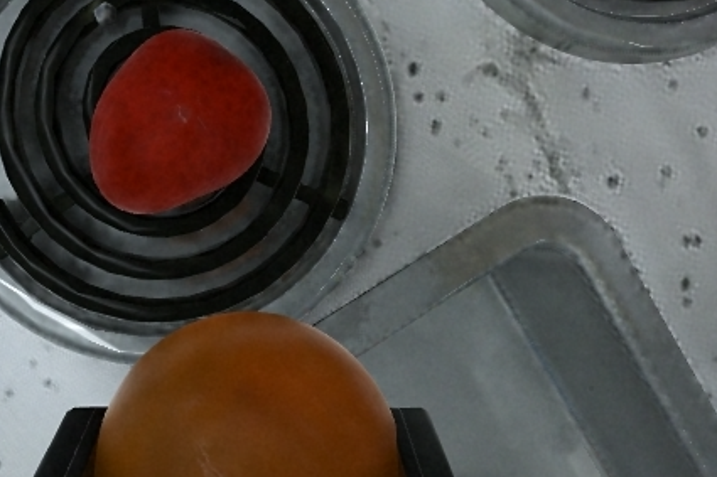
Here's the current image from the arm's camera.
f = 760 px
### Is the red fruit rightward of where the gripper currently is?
No

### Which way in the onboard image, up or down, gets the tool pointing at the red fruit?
Up

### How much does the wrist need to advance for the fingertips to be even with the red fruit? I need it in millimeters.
62 millimetres

